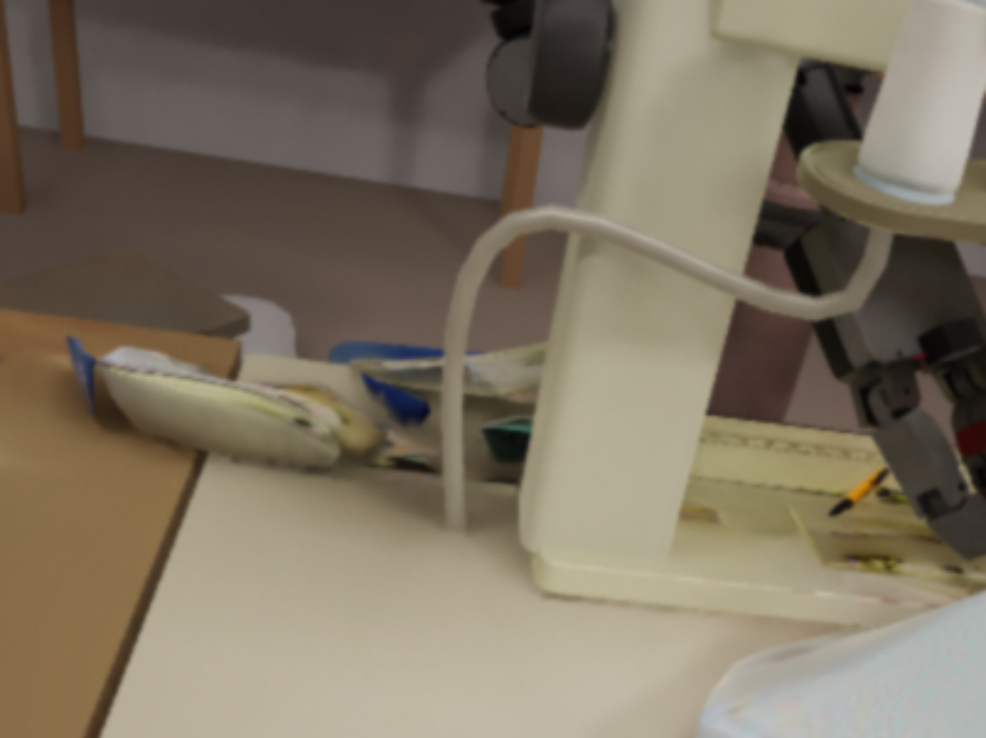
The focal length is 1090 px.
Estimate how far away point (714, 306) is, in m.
0.691
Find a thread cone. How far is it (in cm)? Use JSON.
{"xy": [952, 33], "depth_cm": 52.7}
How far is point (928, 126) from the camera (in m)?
0.546
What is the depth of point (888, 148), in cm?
55.8
